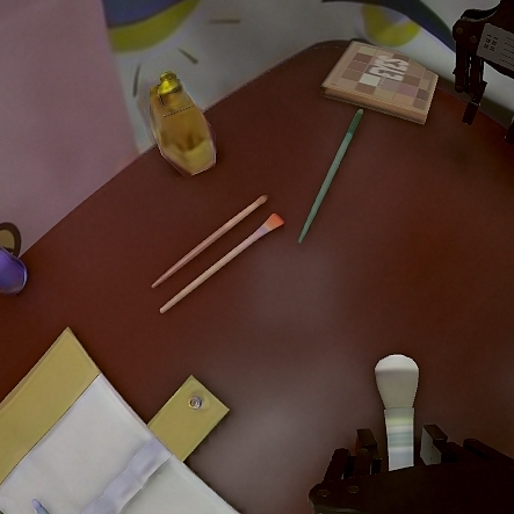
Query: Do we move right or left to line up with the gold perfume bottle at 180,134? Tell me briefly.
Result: Left!
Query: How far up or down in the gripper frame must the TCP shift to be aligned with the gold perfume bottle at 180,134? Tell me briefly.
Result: Approximately 191 millimeters up.
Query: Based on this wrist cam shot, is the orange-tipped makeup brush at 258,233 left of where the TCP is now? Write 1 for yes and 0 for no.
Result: 1
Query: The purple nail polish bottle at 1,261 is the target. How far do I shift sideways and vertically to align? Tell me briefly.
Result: Slide 272 millimeters left and 92 millimeters up.
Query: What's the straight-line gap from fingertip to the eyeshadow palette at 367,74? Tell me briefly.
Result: Around 323 millimeters to the eyeshadow palette.
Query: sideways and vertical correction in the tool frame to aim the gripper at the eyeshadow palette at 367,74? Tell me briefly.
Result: The gripper should go 13 millimeters right and 287 millimeters up.
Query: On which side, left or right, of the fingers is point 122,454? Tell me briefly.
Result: Confirmed: left.
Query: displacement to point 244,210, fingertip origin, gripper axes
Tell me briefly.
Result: Estimate: 92 millimeters left, 136 millimeters up and 87 millimeters forward.
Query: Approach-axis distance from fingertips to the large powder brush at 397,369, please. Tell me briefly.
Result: About 31 millimeters.
